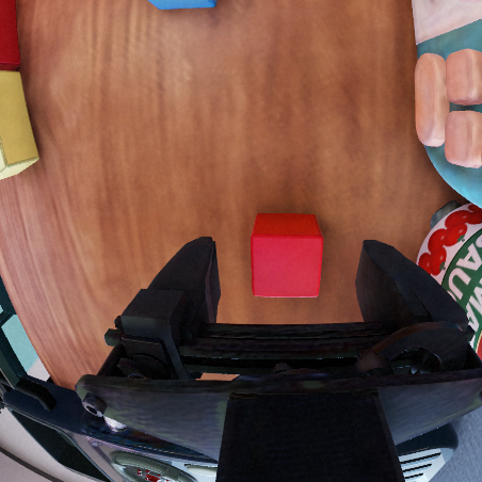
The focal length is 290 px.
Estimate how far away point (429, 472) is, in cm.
18.9
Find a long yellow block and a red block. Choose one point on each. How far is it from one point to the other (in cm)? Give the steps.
Long yellow block: at (17, 150), depth ≈ 11.2 cm
Red block: at (279, 263), depth ≈ 11.9 cm
Difference across the image ≈ 15.5 cm
Depth difference = 11.9 − 11.2 = 0.7 cm
Total distance = √(difference across the image² + depth difference²) = √(15.5² + 0.7²) = 15.5 cm
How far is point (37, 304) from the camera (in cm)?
17.1
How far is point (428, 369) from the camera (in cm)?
6.2
